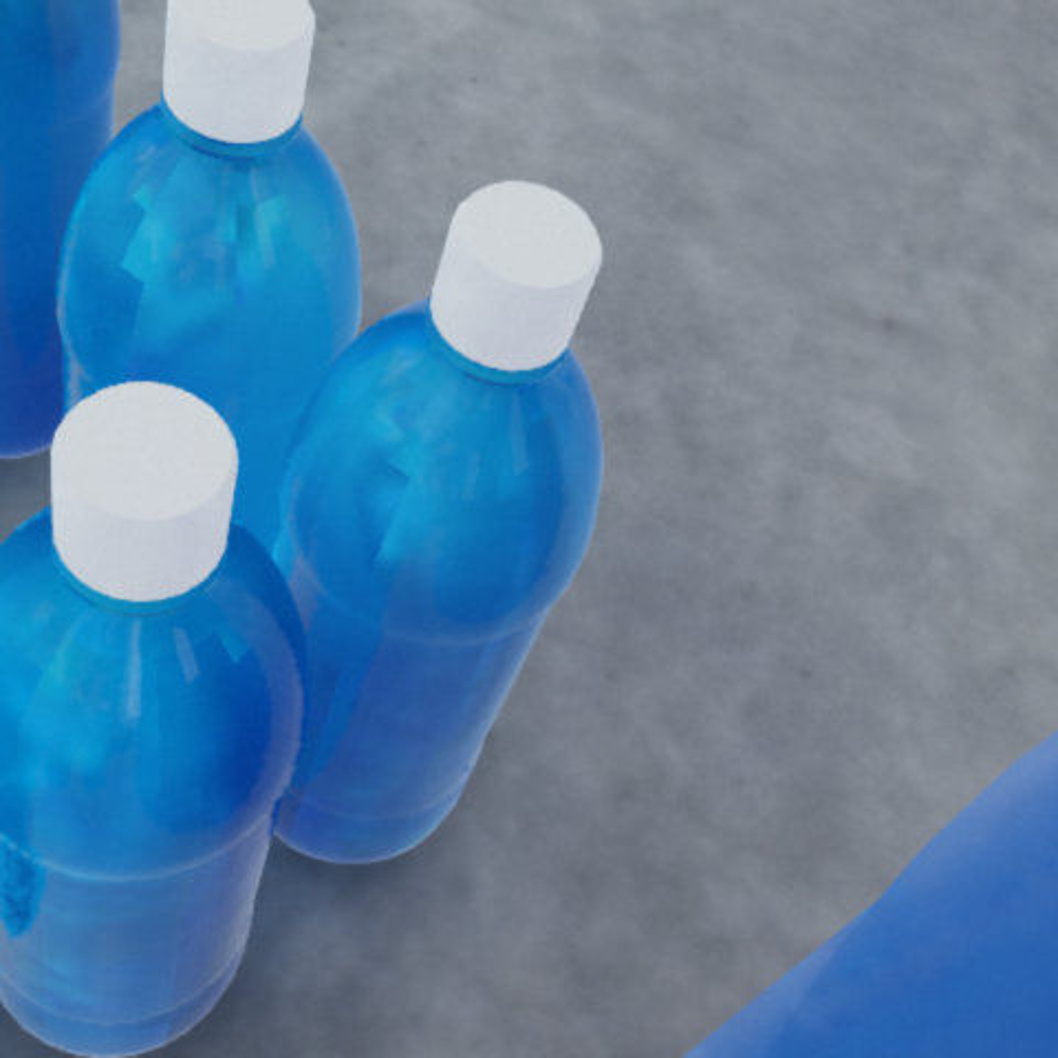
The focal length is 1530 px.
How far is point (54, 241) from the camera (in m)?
0.463
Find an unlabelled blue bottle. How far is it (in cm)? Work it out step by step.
Position in the image: (501, 497)
Edge pixels: (280, 503), (588, 542)
Apparent span = √((588 − 280)² + (542 − 503)²) = 310 px
True span ≈ 7.3 cm
Depth = focal length × true span / apparent span = 1530 × 7.3 / 310 = 36.0 cm
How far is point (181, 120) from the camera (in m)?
0.332
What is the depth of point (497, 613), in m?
0.355
